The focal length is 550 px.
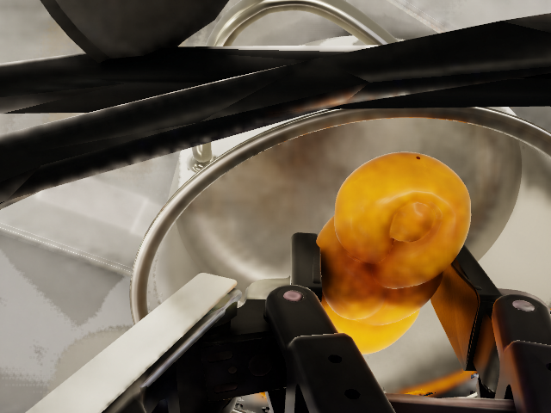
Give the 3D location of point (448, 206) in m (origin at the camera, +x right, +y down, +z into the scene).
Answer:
(0.044, 0.000, 0.138)

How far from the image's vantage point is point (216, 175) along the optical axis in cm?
12.1

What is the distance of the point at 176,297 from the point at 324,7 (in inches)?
2.55

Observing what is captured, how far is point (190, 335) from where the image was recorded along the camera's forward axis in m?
0.10

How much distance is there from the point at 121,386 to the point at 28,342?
0.12 meters

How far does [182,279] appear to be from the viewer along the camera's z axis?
18.6 centimetres

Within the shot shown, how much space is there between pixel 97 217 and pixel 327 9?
0.13 metres

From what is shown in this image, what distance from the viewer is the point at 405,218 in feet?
0.46

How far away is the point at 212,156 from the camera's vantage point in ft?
0.44

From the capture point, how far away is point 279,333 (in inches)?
4.41

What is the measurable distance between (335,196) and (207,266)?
55mm

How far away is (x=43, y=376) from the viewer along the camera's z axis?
18.0 cm

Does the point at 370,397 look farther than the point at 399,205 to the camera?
No

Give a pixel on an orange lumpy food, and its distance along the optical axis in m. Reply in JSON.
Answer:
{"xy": [395, 216], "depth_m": 0.140}

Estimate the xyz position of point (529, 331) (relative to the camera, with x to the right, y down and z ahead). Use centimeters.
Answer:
(5.2, 2.6, 11.3)

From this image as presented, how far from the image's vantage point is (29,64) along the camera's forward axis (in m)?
0.05

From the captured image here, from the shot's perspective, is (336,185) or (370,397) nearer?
(370,397)

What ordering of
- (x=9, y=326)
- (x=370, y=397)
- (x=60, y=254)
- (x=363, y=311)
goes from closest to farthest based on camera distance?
(x=370, y=397) → (x=363, y=311) → (x=9, y=326) → (x=60, y=254)
